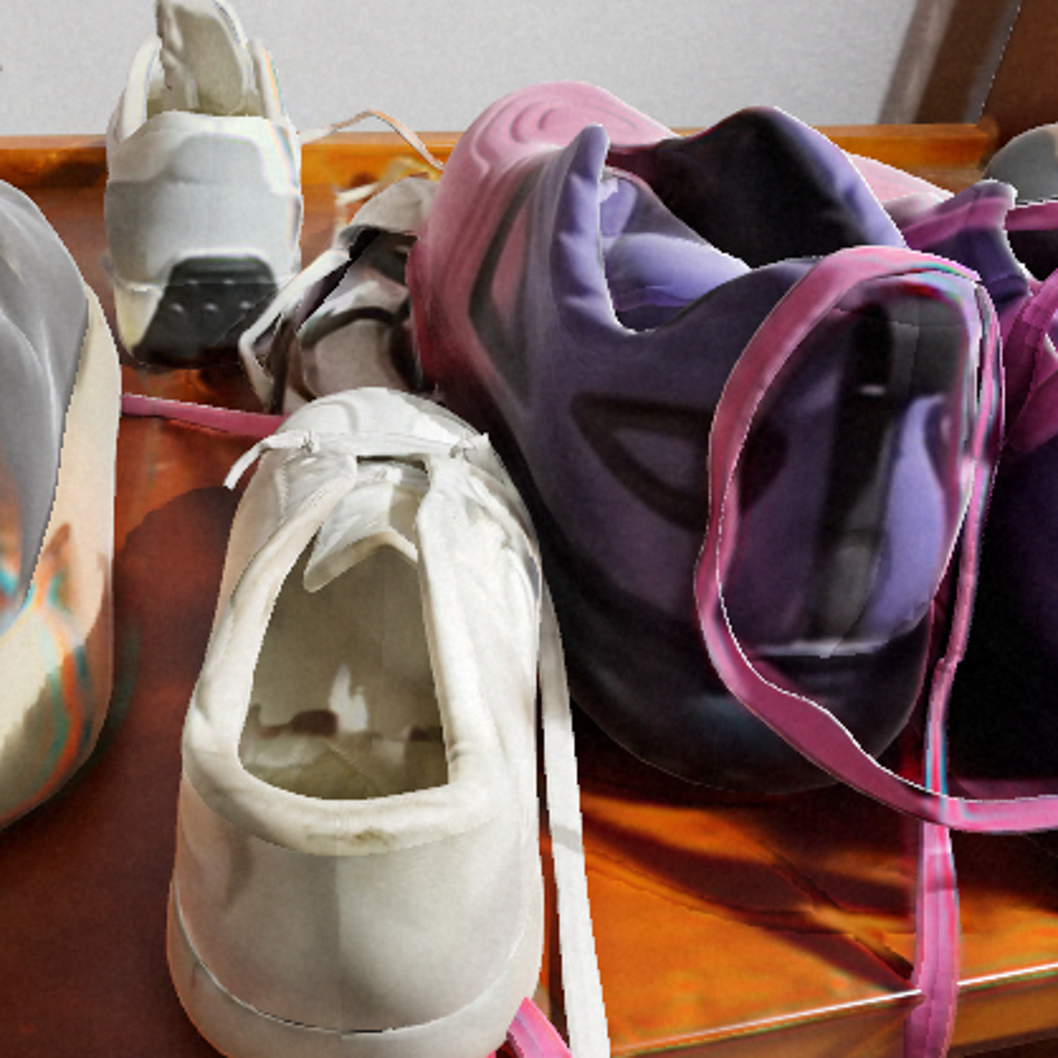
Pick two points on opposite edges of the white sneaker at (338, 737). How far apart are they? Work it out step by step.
True size ≈ 5.9 cm
Edge pixels: (182, 737), (534, 737)
Size in pixels = 534 − 182 = 352 px
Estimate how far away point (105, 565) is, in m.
0.254
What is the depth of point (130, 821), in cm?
20.9
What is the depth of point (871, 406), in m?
0.178
